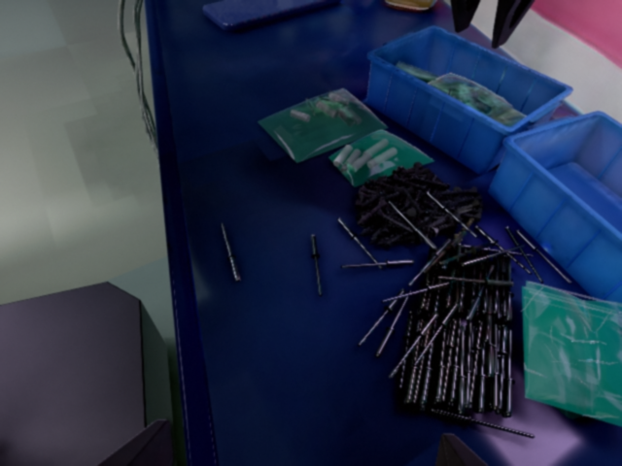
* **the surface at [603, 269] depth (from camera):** 0.240m
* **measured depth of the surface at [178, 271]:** 0.256m
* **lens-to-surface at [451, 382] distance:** 0.207m
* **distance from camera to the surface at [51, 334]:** 0.746m
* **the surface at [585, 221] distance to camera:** 0.242m
